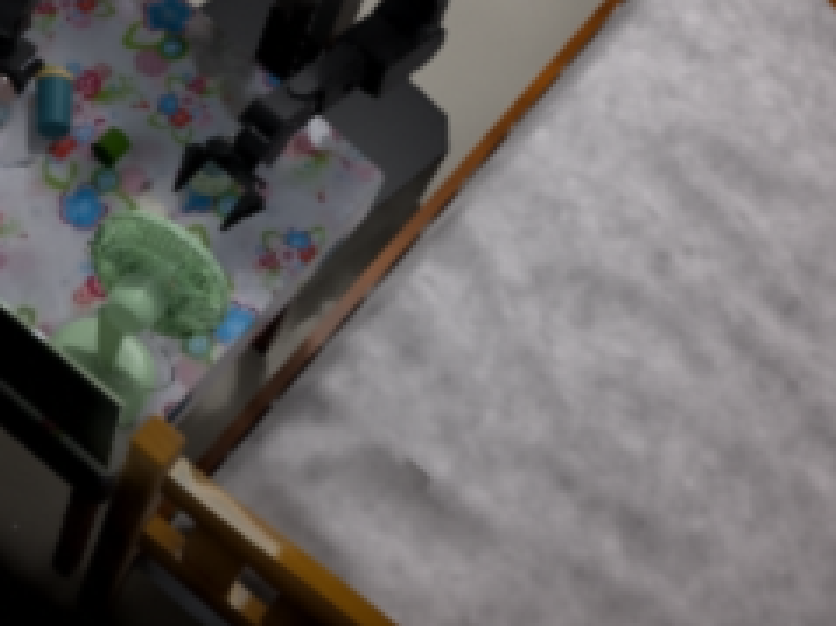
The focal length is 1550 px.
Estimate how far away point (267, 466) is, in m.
2.636
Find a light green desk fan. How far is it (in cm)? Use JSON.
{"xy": [131, 264], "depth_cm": 221.7}
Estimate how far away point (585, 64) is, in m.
3.233
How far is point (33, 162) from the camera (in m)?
2.566
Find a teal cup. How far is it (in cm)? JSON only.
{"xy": [47, 117], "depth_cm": 254.6}
